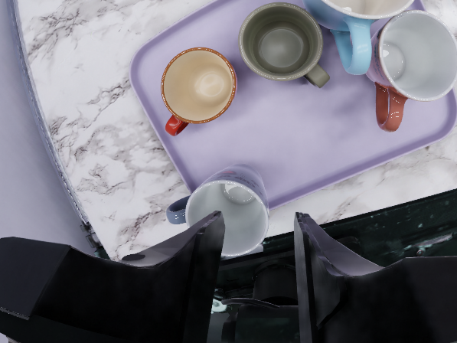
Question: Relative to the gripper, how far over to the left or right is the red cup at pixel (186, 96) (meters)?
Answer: Left: 0.080 meters

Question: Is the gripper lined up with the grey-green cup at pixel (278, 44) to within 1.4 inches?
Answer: Yes

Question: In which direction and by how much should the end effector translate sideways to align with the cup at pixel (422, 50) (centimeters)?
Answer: Right: 13.3 centimeters

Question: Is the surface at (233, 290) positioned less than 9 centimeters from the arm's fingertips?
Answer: No

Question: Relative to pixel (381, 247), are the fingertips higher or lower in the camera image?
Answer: Higher

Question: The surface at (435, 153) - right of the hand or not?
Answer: Yes

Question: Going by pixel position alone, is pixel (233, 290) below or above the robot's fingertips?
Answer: Below

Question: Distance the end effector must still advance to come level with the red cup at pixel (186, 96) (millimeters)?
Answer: 145 millimeters

